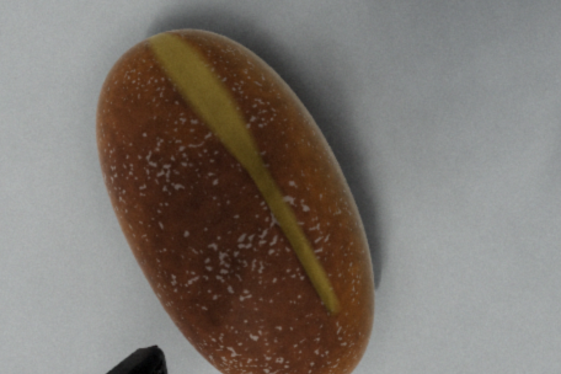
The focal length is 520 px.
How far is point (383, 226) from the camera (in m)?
0.181
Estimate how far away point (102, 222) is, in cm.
18.1
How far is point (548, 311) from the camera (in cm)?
19.0
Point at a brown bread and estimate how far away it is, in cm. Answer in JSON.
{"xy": [224, 134], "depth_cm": 12.8}
